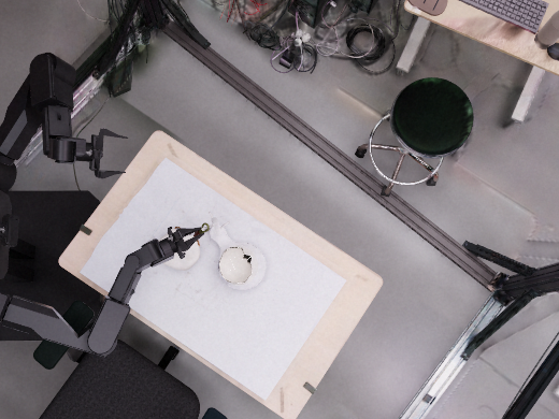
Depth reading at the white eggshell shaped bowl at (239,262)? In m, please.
around 2.45 m
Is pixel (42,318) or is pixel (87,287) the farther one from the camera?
pixel (87,287)
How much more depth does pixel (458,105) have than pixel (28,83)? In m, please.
around 0.57 m
